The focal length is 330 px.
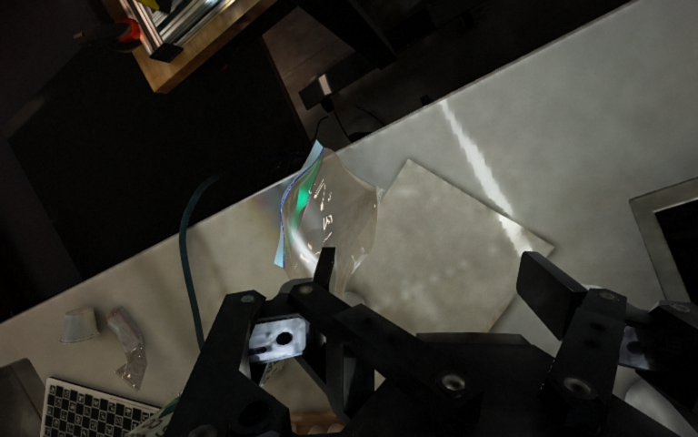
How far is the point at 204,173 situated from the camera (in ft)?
4.90

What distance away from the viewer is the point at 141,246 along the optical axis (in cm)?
172.7

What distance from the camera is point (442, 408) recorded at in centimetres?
6.7

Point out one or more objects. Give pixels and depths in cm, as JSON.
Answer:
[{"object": "clear plastic packet", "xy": [114, 320], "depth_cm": 53.9}, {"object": "white cup", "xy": [79, 332], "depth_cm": 54.0}]

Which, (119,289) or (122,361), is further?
(122,361)

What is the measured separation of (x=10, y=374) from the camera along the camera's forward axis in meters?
1.03

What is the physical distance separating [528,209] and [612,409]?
0.28 meters

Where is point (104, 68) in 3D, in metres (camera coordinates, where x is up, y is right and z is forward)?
(0.687, -1.122, 1.531)

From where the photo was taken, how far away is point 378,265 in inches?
15.10

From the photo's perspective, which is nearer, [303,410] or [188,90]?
[303,410]

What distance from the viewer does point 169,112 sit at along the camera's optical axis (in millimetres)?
1475

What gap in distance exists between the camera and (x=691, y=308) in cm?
10.4

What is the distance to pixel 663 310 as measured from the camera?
0.342ft

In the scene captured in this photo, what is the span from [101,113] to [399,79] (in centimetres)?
143.8

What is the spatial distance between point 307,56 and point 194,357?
1.08 meters

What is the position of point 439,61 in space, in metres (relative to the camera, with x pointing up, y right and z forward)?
(0.516, 0.297, 1.095)

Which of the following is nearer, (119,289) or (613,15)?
(613,15)

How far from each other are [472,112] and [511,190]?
84mm
